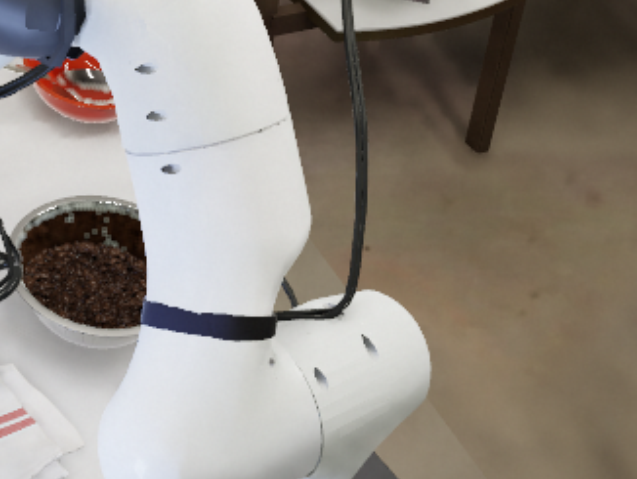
Prompt: which is nearer, the metal bowl near (x=118, y=231) or point (x=301, y=216)
Response: point (x=301, y=216)

Prompt: What's the distance from my viewpoint to the white towel near (x=8, y=431) in feet? Number only.
Response: 5.5

Prompt: Which one is deeper in the image, point (x=481, y=184) or point (x=26, y=145)?
Response: point (x=481, y=184)

Prompt: Is the separation between point (x=213, y=118) and the camera under 6 feet? Write 1 for yes and 0 for no.
Response: 1

Prompt: How far is point (x=288, y=356) from me, looking through this camera in feet? Number only.
Response: 3.7

Prompt: In this image, is point (x=2, y=366) over 3 feet away from the camera? Write 1 for yes and 0 for no.
Response: 1

